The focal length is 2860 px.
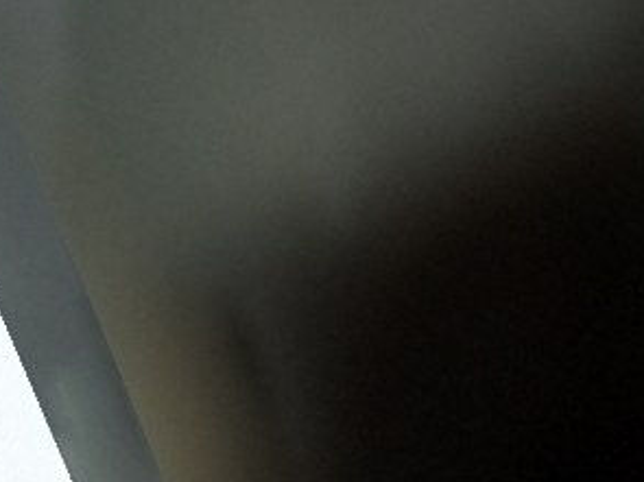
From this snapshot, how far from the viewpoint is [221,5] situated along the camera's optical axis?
3676 millimetres

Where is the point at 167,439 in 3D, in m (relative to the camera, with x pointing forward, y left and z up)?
(3.773, 0.204, -0.262)

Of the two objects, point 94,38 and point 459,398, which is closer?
point 94,38

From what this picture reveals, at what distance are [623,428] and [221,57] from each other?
865 mm

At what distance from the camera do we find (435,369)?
12.934 ft

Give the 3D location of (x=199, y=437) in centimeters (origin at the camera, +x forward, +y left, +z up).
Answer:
(379.5, 16.2, -26.0)

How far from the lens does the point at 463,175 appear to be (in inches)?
153.43

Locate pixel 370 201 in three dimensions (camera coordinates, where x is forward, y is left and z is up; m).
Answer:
(3.838, -0.064, 0.053)

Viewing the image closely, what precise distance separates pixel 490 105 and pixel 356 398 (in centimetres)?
43.7

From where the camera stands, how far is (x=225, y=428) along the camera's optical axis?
12.501ft

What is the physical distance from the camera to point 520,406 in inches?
158.28

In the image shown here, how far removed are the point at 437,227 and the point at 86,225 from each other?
0.518m

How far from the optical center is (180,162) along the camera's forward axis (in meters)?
3.696

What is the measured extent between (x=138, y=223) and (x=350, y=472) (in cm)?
49.2

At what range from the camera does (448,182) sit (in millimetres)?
3888

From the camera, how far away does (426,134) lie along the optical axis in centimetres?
385.6

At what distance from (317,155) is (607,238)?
48.7 centimetres

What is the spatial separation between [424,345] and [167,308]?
0.398 meters

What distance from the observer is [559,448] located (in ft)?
13.341

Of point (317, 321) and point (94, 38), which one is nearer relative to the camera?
point (94, 38)
